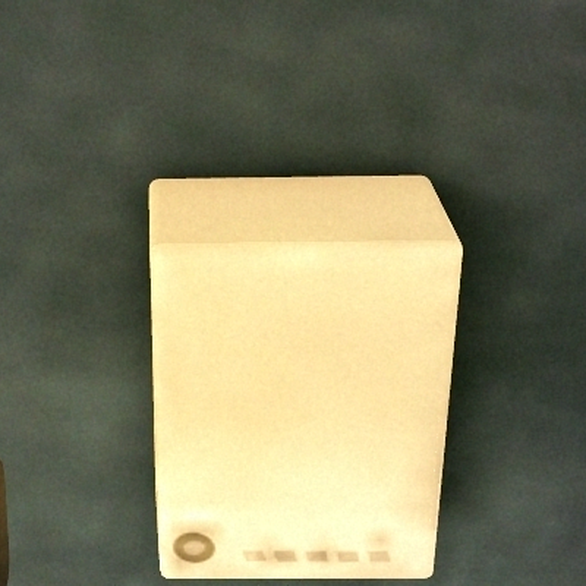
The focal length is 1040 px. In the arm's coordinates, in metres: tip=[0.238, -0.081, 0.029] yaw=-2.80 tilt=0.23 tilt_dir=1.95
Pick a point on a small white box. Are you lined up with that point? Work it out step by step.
Small white box: pixel (356, 280)
Spot straight below the gripper: (295, 401)
Error right in the image ≈ 0.009 m
Error up in the image ≈ 0.023 m
Image right, in the arm's axes = (cos(yaw), sin(yaw)) = (cos(-2.80), sin(-2.80)) = (-0.942, -0.335)
Image up, in the arm's axes = (-sin(yaw), cos(yaw)) = (0.335, -0.942)
Move = error right × image right + error up × image up = 0.009 × (-0.942, -0.335) + 0.023 × (0.335, -0.942) = (-0.001, -0.025) m
Target = tip + move = (0.238, -0.081) + (-0.001, -0.025) = (0.237, -0.106) m
Length of the move = √((-0.001)² + (-0.025)²) = 0.025 m
Lined up (within 0.02 m)? 0.025 ≥ 0.02, so no
